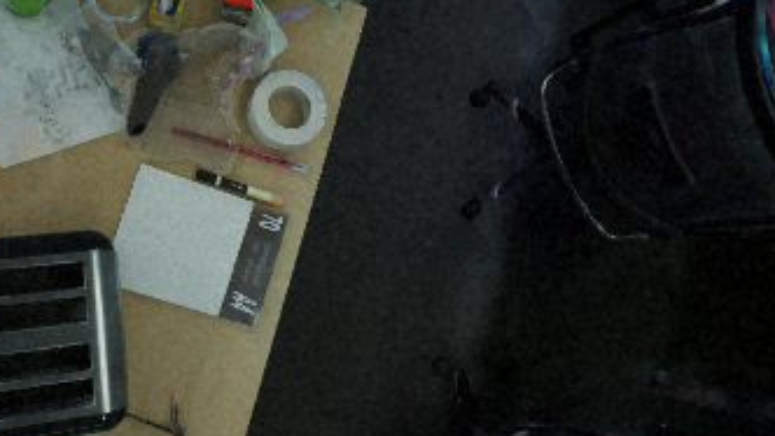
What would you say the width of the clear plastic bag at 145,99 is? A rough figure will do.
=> About 22 cm
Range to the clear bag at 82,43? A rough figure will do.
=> About 103 cm
